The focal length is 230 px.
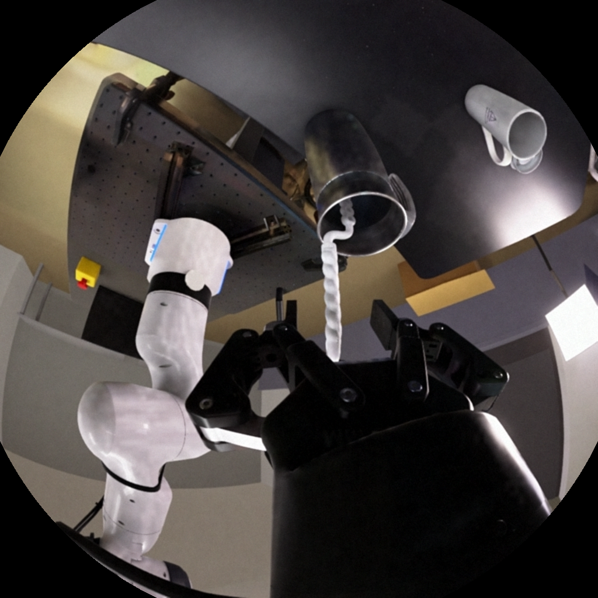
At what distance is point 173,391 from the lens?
0.285m

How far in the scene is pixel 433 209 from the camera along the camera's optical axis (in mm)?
429

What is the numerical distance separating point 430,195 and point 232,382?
50.5 cm

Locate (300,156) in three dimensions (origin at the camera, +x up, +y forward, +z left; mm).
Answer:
(657, 910, -7)

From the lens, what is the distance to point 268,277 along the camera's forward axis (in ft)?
2.010

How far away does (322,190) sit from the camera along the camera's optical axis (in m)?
0.196

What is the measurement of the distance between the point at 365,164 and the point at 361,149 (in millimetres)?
30

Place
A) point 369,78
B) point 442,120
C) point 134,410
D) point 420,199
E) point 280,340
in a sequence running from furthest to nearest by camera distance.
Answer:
point 420,199
point 442,120
point 369,78
point 134,410
point 280,340

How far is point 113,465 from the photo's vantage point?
0.487 ft

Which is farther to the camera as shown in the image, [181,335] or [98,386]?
[181,335]

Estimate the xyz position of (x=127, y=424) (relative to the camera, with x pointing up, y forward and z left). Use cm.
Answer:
(-13.2, 16.6, 18.1)

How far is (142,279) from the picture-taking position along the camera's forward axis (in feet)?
2.084

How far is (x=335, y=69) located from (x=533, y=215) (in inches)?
25.27

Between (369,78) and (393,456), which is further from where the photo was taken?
(369,78)

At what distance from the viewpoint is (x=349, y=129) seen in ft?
0.699

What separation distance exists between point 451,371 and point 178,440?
1.002 ft

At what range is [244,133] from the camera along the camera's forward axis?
2.044ft

